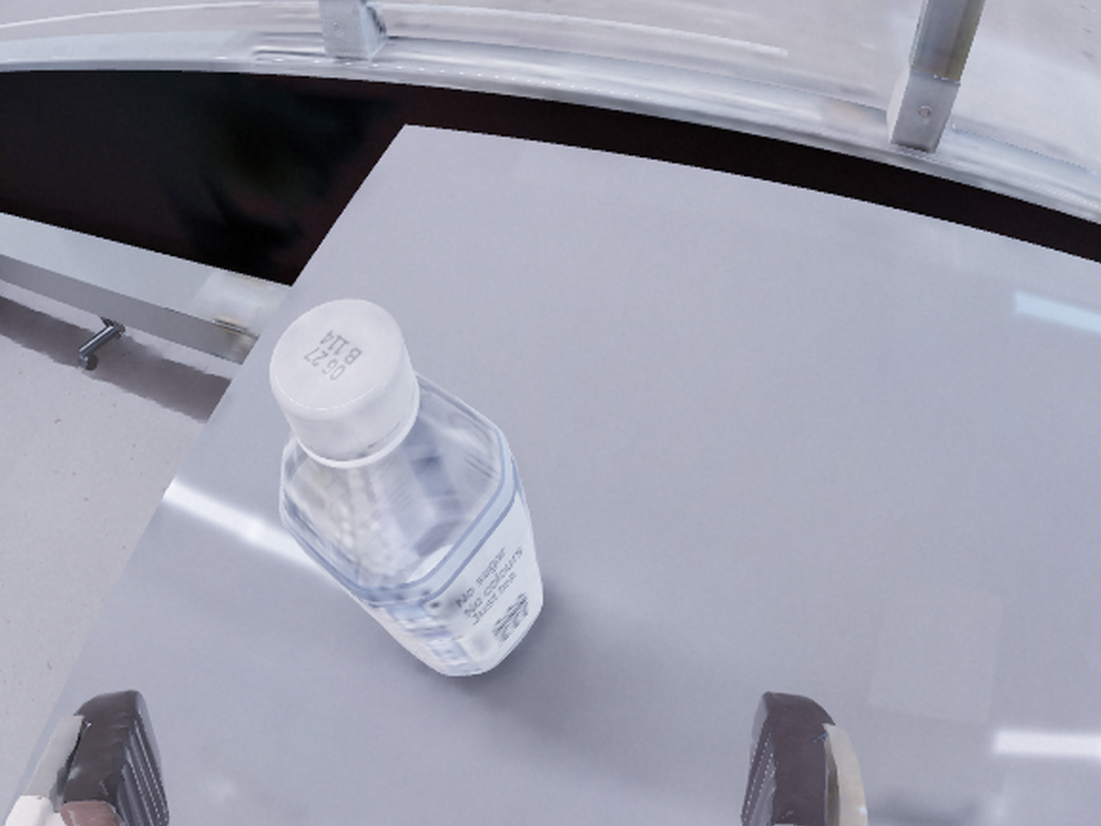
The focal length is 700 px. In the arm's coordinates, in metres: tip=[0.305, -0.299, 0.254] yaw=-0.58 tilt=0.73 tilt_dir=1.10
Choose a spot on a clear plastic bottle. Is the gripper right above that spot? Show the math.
Clear plastic bottle: pixel (462, 538)
Going straight down, the gripper lands at: (509, 757)
Gap right in the picture ≈ 0.001 m
Gap up in the picture ≈ 0.050 m
Picture right, in the arm's axes = (cos(yaw), sin(yaw)) = (cos(-0.58), sin(-0.58)) = (0.836, -0.548)
Picture up, in the arm's axes = (-sin(yaw), cos(yaw)) = (0.548, 0.836)
Move = gap right × picture right + gap up × picture up = 0.001 × (0.836, -0.548) + 0.050 × (0.548, 0.836) = (0.028, 0.041) m
New position = tip + move = (0.305, -0.299) + (0.028, 0.041) = (0.333, -0.258) m
Length of the move = √(0.028² + 0.041²) = 0.050 m
Lined up (within 0.02 m)? 0.050 ≥ 0.02, so no
